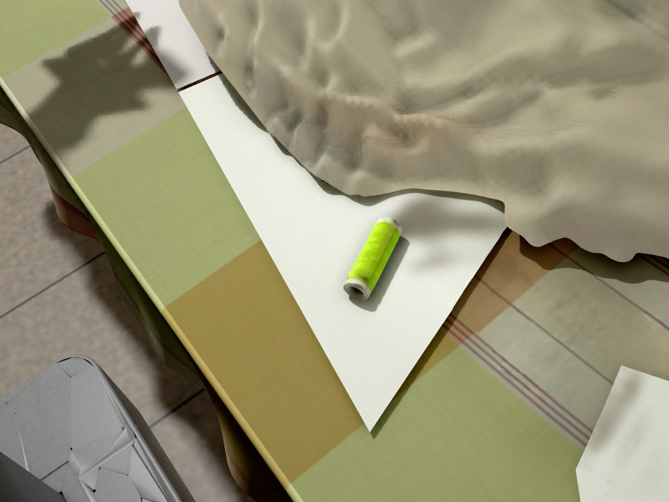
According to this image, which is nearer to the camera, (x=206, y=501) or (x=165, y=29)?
(x=165, y=29)

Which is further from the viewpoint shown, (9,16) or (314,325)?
(9,16)

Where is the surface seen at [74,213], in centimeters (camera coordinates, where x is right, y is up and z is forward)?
(-28.9, 4.2, 84.6)

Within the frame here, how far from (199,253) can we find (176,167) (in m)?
0.10

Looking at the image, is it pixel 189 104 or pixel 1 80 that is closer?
pixel 189 104

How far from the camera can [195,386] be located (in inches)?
54.01

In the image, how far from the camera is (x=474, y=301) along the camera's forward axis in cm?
55.3

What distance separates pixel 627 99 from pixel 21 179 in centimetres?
146.6

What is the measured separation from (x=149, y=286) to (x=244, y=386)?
0.398ft

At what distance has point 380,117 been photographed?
24.90 inches

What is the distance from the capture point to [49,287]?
1539 millimetres

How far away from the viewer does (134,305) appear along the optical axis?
30.31 inches

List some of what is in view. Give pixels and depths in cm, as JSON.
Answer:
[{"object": "neon green thread spool", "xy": [356, 278], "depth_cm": 55.0}]

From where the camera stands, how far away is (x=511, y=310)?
54.5cm

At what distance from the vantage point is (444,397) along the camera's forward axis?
515 millimetres

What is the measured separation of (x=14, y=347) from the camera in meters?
1.47

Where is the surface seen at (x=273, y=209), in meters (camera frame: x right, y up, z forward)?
(-0.050, 0.034, 0.623)

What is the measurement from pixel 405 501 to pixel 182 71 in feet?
1.50
